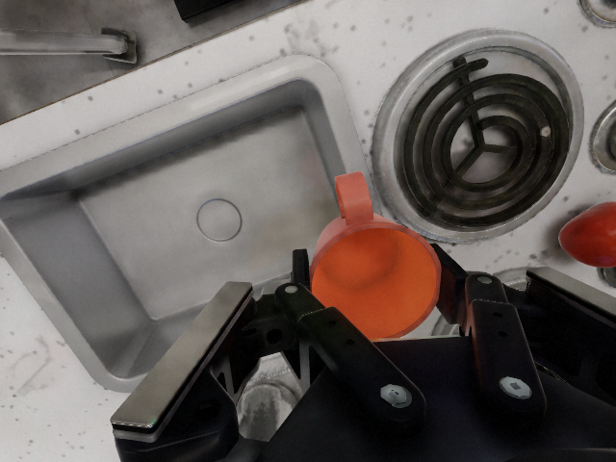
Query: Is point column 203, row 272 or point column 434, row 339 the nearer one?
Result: point column 434, row 339
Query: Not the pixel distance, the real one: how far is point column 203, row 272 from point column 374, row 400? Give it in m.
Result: 0.273
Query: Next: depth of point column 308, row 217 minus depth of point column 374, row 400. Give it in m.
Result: 0.235
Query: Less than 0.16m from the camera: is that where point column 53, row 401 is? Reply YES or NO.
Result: NO
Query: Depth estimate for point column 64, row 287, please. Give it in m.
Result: 0.254
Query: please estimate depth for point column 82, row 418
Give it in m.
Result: 0.286
